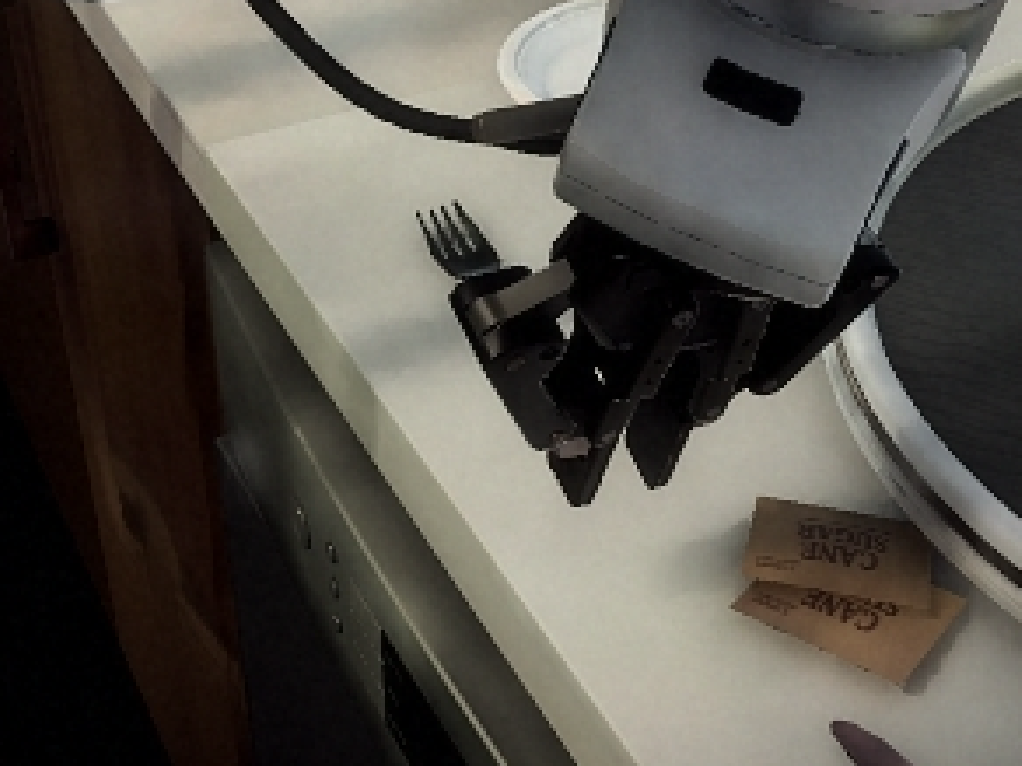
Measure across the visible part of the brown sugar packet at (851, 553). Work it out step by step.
Physical size: about 6.0 cm
Endpoints: (749, 534), (930, 568)
Apparent size = sqrt((930 - 749)^2 + (568 - 534)^2) = 184 px
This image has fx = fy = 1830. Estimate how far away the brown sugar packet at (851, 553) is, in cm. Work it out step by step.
Distance = focal length * physical size / apparent size = 1830 * 6.0 / 184 = 59.7 cm
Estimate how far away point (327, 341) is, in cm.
72.2
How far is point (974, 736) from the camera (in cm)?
54.7
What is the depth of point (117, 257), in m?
1.12
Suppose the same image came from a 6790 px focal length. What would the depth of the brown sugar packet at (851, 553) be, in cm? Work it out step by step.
Distance = focal length * physical size / apparent size = 6790 * 6.0 / 184 = 221.4 cm
